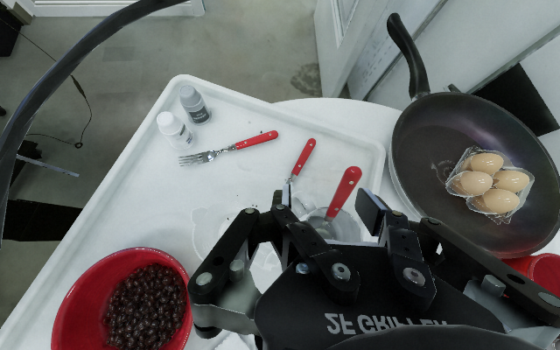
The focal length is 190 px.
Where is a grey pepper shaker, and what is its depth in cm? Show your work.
Pixel: (201, 114)
Opposite edges: (182, 85), (204, 124)
Apparent span = sqrt((204 - 182)^2 + (124 - 85)^2) = 45 px
Actual span ≈ 7.7 cm
Depth = focal length * actual span / apparent span = 190 * 7.7 / 45 = 32.5 cm
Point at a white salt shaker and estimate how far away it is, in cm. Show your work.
Pixel: (165, 121)
Opposite edges: (159, 114), (190, 147)
Apparent span = sqrt((190 - 159)^2 + (147 - 114)^2) = 45 px
Actual span ≈ 7.7 cm
Depth = focal length * actual span / apparent span = 190 * 7.7 / 45 = 32.5 cm
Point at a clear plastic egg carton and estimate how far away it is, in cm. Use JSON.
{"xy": [504, 193], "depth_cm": 31.0}
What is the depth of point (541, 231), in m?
0.324
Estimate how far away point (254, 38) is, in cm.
144.5
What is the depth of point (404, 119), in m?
0.395
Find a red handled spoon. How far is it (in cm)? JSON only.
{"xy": [348, 178], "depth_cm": 20.2}
